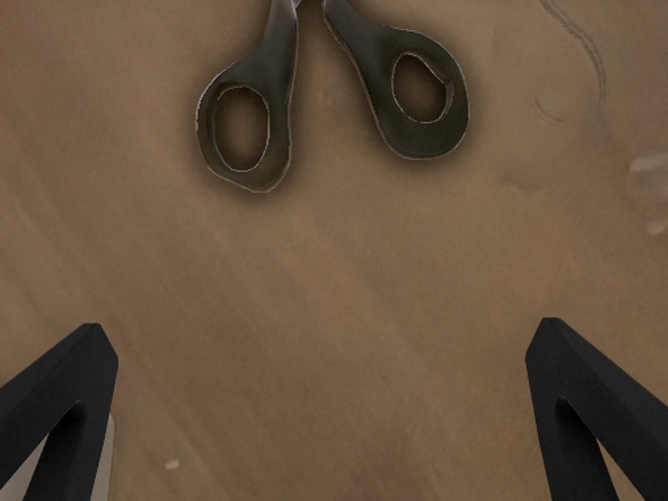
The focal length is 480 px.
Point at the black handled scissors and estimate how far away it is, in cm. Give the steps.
Location: (349, 30)
Endpoints: (363, 87), (444, 47)
Apparent span = √((444 - 363)² + (87 - 47)²) = 90 px
Real span ≈ 2.9 cm
Depth = focal length · real span / apparent span = 480 · 2.9 / 90 = 15.5 cm
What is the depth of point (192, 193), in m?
0.165
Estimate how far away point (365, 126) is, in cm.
16.4
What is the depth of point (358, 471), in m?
0.161
